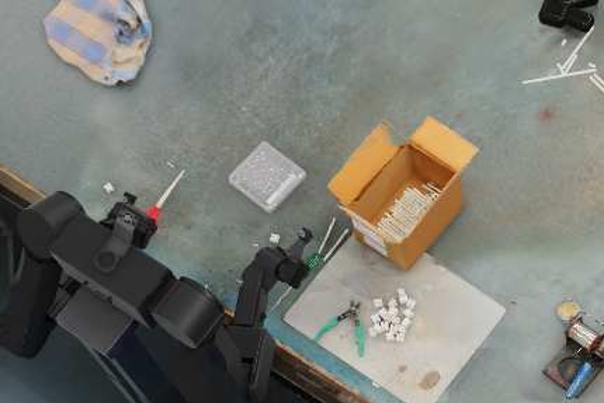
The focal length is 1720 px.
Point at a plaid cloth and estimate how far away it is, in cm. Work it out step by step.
Location: (94, 27)
Opposite edges: (49, 43), (150, 43)
Apparent span = 150 − 49 = 101 px
Physical span ≈ 28.6 cm
Distance from the camera = focal length × physical span ÷ apparent span = 1720 × 28.6 ÷ 101 = 487.0 cm
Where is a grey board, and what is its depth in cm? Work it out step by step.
Location: (441, 334)
Opposite edges: (356, 370), (433, 257)
Apparent span = √((433 − 356)² + (370 − 257)²) = 137 px
Physical span ≈ 34.3 cm
Distance from the camera = focal length × physical span ÷ apparent span = 1720 × 34.3 ÷ 137 = 430.6 cm
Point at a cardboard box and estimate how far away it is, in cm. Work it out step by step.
Location: (419, 159)
Opposite edges: (358, 240), (450, 129)
Apparent span = √((450 − 358)² + (240 − 129)²) = 144 px
Physical span ≈ 35.5 cm
Distance from the camera = focal length × physical span ÷ apparent span = 1720 × 35.5 ÷ 144 = 424.0 cm
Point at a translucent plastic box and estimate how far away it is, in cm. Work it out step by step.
Location: (267, 180)
Opposite edges: (248, 197), (285, 157)
Apparent span = √((285 − 248)² + (197 − 157)²) = 54 px
Physical span ≈ 14.3 cm
Distance from the camera = focal length × physical span ÷ apparent span = 1720 × 14.3 ÷ 54 = 455.5 cm
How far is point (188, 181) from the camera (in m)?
4.456
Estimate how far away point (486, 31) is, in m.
4.490
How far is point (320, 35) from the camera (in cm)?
457.5
